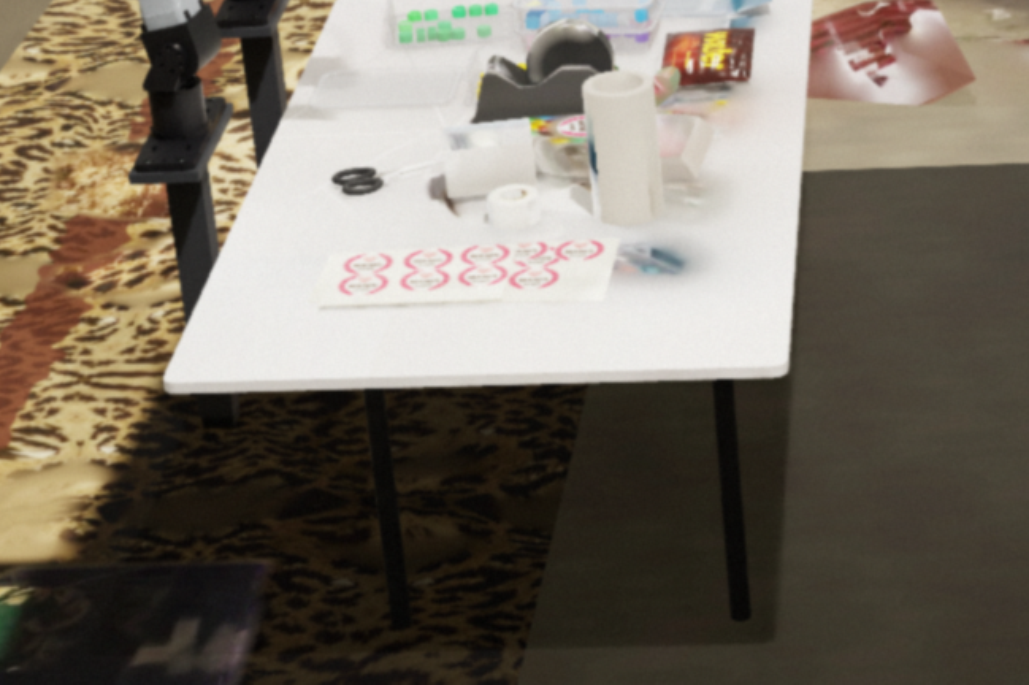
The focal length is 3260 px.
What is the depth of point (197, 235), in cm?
379.2
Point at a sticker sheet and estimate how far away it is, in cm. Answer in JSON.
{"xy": [585, 267], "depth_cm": 339.2}
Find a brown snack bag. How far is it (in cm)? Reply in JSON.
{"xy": [688, 56], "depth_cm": 390.0}
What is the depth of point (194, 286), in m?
3.816
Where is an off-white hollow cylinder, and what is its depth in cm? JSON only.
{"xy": [627, 184], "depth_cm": 346.7}
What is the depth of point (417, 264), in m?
3.418
